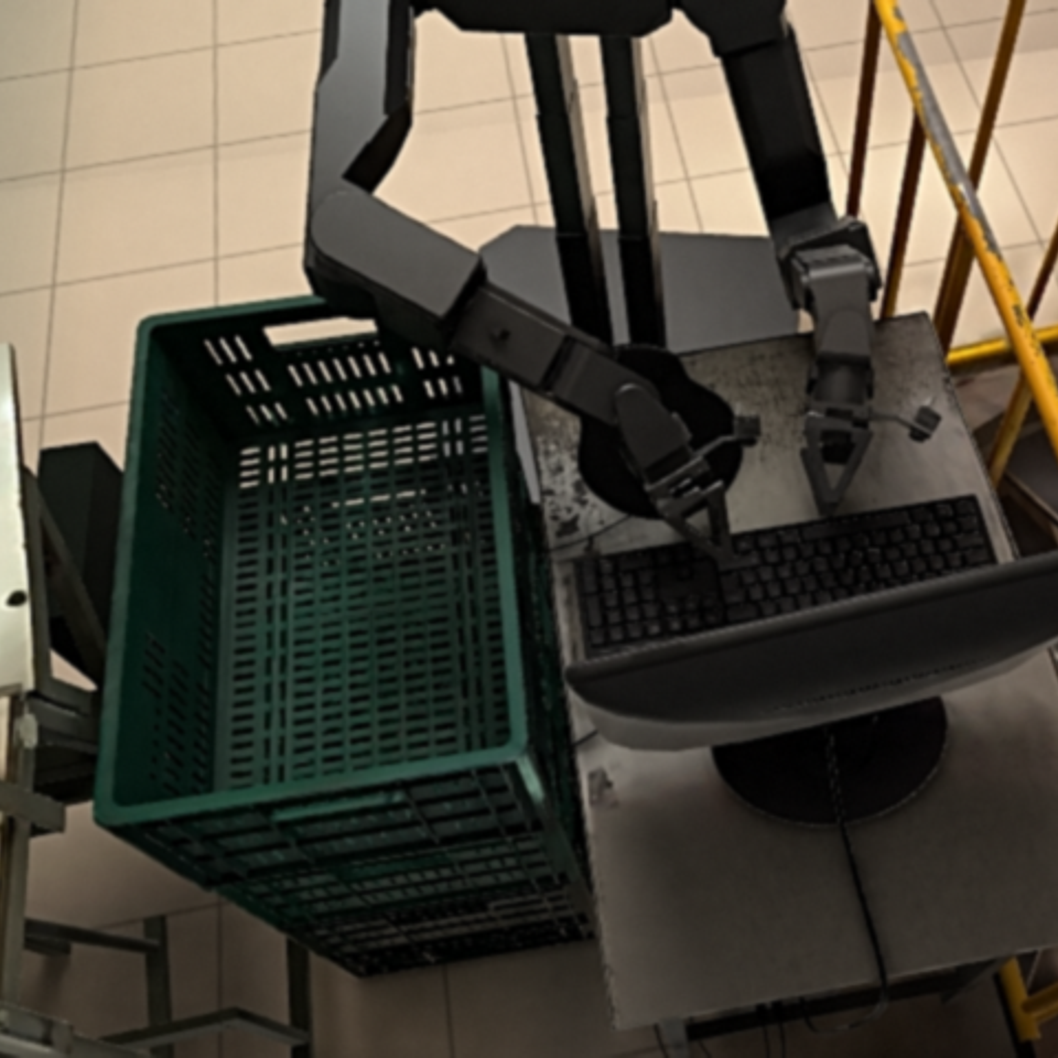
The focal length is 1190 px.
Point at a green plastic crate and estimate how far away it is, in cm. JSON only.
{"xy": [188, 832], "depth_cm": 113.5}
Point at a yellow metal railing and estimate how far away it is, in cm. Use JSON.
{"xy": [953, 166], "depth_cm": 138.4}
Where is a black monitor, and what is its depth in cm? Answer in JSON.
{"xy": [929, 653], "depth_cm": 87.8}
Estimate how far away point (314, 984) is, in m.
1.832
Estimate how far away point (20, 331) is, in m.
2.477
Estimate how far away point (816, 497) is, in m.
1.280
